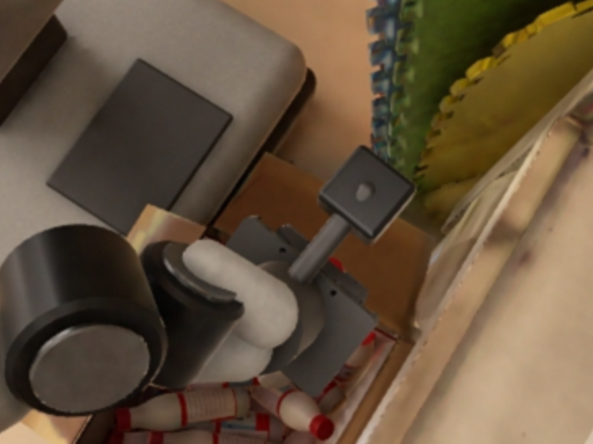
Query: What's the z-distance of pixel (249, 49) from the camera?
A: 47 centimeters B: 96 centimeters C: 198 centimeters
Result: B
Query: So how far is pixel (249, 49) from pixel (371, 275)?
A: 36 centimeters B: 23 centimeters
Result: A
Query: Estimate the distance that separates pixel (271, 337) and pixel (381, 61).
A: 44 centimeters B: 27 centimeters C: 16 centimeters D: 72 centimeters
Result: A
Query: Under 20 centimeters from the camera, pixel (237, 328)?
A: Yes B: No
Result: B
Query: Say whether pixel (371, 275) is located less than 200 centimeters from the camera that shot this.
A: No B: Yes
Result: B
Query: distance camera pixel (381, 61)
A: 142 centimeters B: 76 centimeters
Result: B
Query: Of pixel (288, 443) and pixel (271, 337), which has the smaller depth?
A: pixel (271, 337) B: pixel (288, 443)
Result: A
